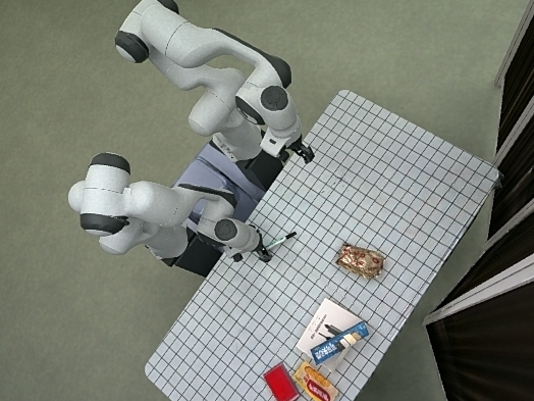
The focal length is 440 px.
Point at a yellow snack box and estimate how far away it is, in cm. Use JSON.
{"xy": [309, 377], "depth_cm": 151.8}
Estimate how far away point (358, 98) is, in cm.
175.8
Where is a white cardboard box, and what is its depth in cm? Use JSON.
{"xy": [335, 320], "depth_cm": 151.8}
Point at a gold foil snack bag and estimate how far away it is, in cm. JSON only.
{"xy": [373, 264], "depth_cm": 155.0}
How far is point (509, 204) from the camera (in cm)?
180.3
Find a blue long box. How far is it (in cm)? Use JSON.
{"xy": [337, 342], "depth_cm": 145.3}
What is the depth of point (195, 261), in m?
1.887
